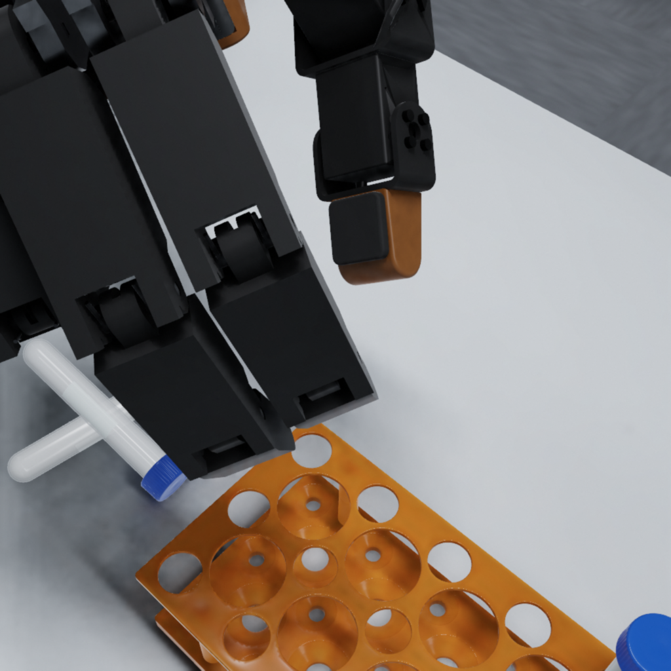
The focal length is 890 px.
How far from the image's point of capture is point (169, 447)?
229mm

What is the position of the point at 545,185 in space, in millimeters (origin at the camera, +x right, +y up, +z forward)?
(131, 94, 557)

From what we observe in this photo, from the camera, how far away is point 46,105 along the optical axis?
0.617 feet

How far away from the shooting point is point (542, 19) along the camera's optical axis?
6.506 feet

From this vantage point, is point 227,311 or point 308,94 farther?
point 308,94

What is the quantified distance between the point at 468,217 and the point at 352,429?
16.7 cm

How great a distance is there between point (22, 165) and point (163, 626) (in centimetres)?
24.4

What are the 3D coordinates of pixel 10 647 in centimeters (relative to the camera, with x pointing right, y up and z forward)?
(-13.7, -13.2, 37.7)

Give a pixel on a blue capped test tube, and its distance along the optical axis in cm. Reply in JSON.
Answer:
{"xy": [48, 361], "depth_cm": 42.2}

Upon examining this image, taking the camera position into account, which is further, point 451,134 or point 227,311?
point 451,134

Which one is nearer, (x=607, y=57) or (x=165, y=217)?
(x=165, y=217)

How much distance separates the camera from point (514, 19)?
6.504ft

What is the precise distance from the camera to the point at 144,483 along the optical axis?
407mm

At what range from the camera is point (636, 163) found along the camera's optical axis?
0.570 m

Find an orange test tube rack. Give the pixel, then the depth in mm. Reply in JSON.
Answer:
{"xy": [339, 522], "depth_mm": 405}

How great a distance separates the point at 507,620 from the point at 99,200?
0.907 ft

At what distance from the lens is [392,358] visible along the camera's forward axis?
0.472 metres

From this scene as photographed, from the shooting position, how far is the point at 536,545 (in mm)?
407

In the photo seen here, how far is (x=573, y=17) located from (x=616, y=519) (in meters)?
1.808
